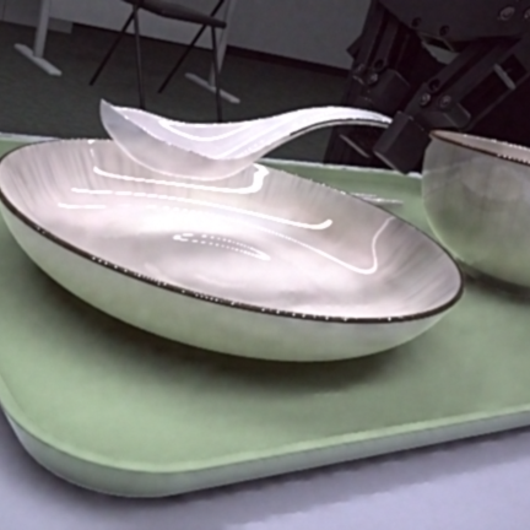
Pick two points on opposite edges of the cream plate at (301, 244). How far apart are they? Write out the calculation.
Actual size ≈ 16.3 cm
Opposite edges: (3, 218), (462, 294)
Size in the image = √((462 - 3)² + (294 - 218)²) = 465 px
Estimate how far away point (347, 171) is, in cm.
52.8
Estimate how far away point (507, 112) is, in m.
1.474
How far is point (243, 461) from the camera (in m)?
0.194
